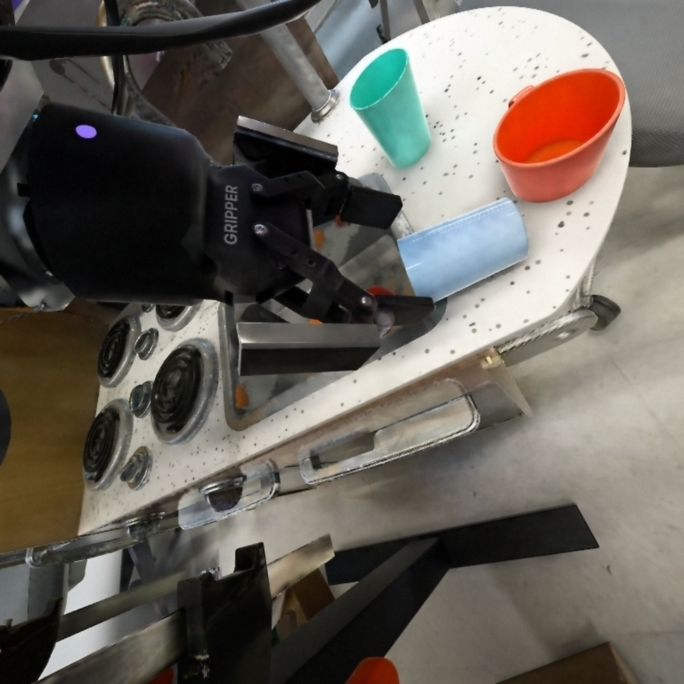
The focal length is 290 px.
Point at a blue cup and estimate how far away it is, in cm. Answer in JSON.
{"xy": [484, 248], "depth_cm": 16.3}
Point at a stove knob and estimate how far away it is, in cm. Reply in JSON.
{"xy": [135, 460], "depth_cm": 36.3}
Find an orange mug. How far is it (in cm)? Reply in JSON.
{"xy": [584, 102], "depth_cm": 16.5}
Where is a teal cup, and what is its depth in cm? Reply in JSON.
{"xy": [405, 141], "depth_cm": 23.6}
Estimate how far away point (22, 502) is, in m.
0.403
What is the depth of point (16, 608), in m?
0.668
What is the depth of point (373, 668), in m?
0.191
